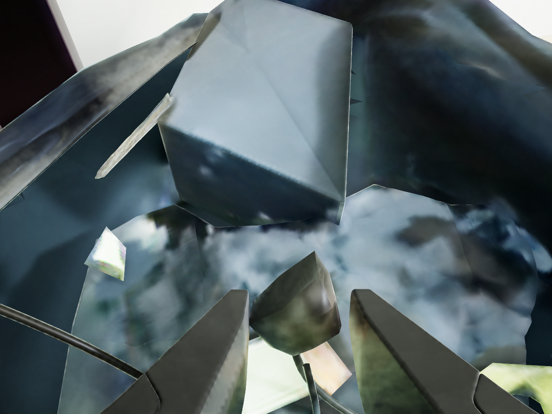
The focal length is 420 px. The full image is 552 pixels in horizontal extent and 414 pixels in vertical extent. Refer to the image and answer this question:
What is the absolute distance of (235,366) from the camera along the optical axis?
0.240ft

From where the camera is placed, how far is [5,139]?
191 millimetres

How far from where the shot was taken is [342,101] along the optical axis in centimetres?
14.6

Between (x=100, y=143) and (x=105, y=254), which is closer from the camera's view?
(x=105, y=254)

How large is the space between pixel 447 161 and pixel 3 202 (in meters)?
0.15

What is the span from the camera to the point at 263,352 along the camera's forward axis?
121 millimetres

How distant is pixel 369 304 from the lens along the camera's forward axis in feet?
0.27

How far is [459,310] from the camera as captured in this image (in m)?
0.13

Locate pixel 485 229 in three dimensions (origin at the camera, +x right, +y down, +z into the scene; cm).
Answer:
(7.3, 0.8, 14.6)

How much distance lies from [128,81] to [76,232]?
7.3cm

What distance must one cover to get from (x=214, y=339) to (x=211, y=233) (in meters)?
0.09

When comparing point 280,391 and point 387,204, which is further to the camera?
point 387,204

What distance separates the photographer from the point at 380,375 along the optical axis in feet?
0.24

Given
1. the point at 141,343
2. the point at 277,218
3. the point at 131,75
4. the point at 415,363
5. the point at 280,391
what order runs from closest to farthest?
the point at 415,363 < the point at 280,391 < the point at 141,343 < the point at 277,218 < the point at 131,75

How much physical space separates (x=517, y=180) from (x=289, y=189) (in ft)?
0.24

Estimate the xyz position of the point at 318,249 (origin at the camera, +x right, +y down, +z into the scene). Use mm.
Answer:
(15, 14, 142)

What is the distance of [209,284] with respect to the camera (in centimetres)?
14.2
